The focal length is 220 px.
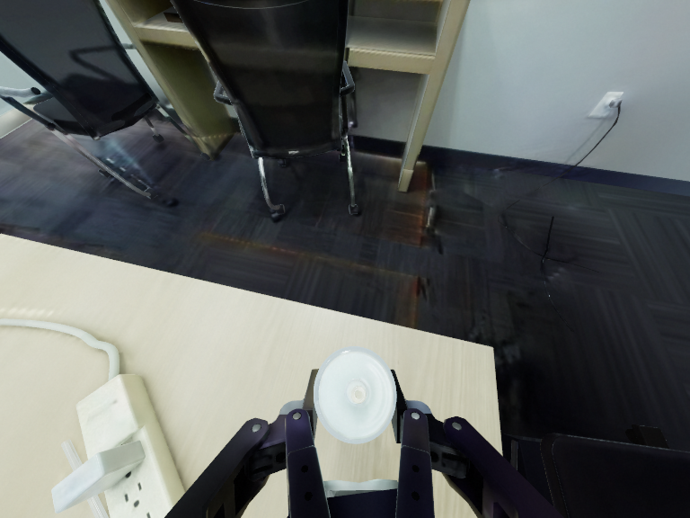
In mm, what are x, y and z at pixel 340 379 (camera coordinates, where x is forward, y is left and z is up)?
(115, 2, -64)

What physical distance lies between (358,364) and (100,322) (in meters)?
0.435

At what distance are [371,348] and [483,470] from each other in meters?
0.230

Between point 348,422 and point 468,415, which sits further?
point 468,415

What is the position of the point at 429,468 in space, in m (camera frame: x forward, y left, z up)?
(0.082, -0.032, -0.079)

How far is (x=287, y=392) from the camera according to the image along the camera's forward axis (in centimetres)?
28.5

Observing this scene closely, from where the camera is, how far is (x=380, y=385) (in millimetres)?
113

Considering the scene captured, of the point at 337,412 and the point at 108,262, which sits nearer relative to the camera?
the point at 337,412

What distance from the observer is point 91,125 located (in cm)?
102.7

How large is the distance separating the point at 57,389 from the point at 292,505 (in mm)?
434

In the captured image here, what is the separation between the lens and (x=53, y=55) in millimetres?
845

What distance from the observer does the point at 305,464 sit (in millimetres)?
83

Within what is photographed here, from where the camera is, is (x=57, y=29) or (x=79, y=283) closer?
(x=79, y=283)

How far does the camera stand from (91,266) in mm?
373

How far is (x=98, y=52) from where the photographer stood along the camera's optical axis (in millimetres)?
942

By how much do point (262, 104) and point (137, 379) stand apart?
2.755 ft

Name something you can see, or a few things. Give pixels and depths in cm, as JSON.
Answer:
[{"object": "white power cord", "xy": [112, 367], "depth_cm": 28.5}, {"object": "white plug adapter", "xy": [64, 494], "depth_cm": 18.6}, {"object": "chair", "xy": [71, 61], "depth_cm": 88.6}]

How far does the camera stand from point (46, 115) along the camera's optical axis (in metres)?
1.058
